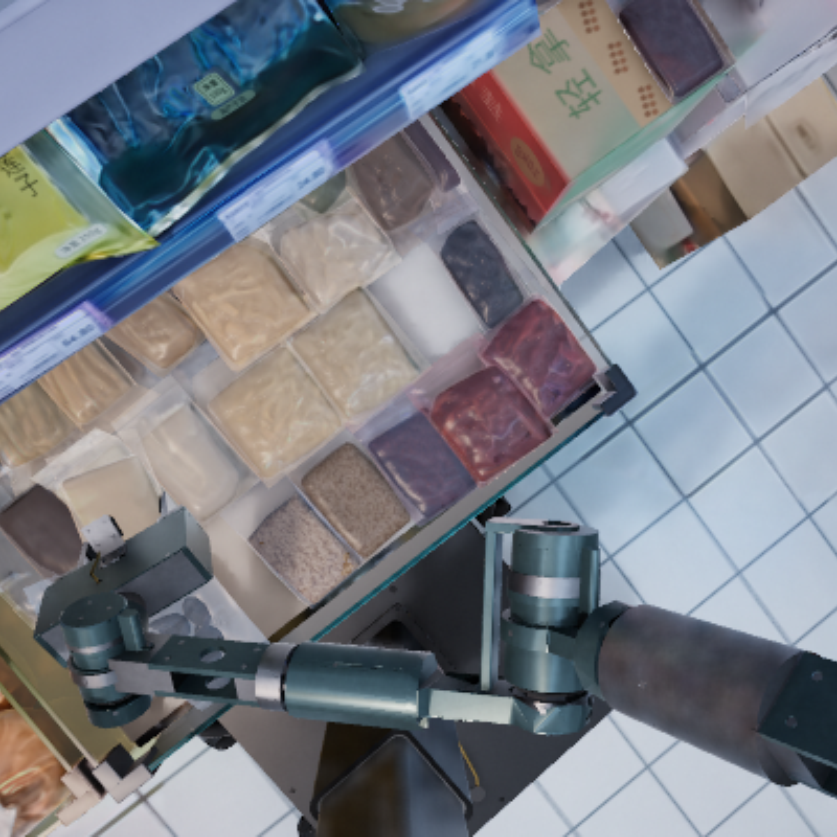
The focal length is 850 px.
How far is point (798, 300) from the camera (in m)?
1.90
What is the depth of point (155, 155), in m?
0.58
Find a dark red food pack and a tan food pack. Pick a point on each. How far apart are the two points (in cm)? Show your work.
Dark red food pack: at (488, 406), depth: about 95.4 cm
Tan food pack: at (258, 293), depth: about 92.9 cm
Difference in the image plane: about 27.9 cm
Depth difference = 95.4 - 92.9 = 2.5 cm
Total distance = sqrt(difference in the image plane^2 + depth difference^2) = sqrt(27.9^2 + 2.5^2) = 28.0 cm
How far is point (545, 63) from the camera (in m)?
0.88
